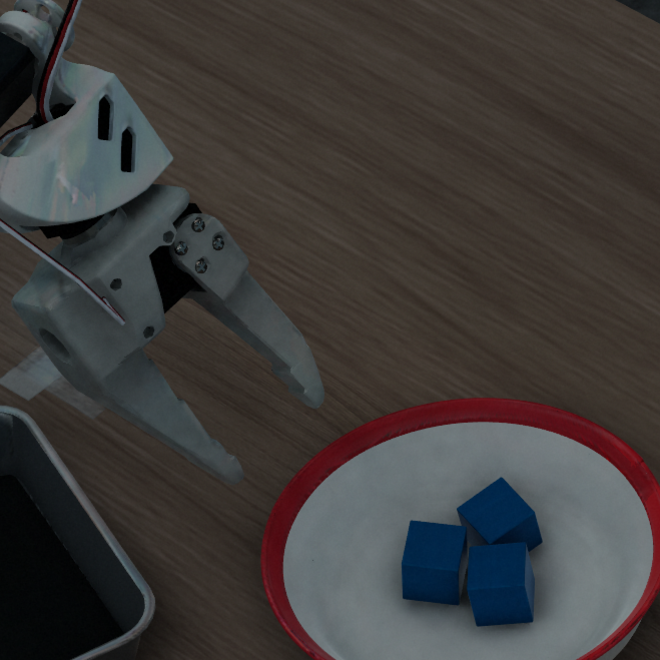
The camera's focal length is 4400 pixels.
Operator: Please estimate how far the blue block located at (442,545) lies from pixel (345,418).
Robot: 0.3 feet
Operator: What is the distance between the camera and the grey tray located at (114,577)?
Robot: 5.1 feet
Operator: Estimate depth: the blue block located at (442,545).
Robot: 5.1 feet
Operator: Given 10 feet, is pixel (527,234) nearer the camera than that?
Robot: yes
